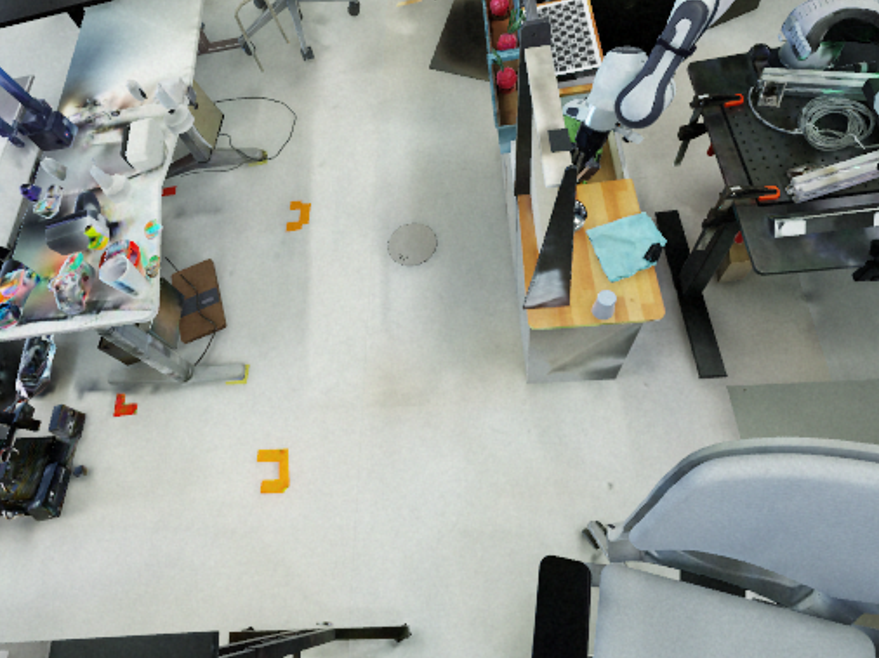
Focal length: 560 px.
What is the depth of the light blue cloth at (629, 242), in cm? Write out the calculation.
Real size ≈ 16.2 cm
Opposite edges: (597, 257), (658, 230)
Size in the image = √((658 − 597)² + (257 − 230)²) = 67 px
Distance from the camera = focal length × real size ÷ size in the image = 560 × 16.2 ÷ 67 = 135.4 cm
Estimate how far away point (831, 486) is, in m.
0.701
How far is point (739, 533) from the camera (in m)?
0.876
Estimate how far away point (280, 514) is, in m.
1.832
